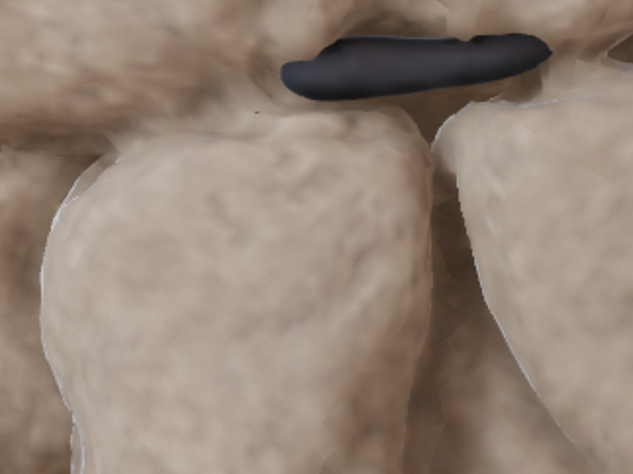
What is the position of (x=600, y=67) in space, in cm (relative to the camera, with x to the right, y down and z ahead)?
(1.8, -1.1, 8.2)

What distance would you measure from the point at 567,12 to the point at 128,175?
2.9 centimetres

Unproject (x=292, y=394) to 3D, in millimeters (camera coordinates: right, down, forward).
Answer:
(-1, 10, 77)

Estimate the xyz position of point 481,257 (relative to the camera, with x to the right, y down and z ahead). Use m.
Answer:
(0.010, 0.001, 0.079)

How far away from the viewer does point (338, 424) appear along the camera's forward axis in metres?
0.077

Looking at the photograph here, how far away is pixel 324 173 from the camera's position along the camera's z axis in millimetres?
78

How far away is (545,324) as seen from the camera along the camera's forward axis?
7.7 cm

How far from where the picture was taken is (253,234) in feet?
0.256

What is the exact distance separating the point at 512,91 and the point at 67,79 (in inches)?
1.13

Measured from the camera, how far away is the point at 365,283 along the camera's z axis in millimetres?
77

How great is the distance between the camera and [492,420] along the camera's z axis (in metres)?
0.084

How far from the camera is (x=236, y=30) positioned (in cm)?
7.9

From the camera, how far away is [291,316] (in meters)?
0.078

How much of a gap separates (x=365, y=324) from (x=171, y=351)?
0.012 metres

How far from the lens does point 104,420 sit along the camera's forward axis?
3.22 inches
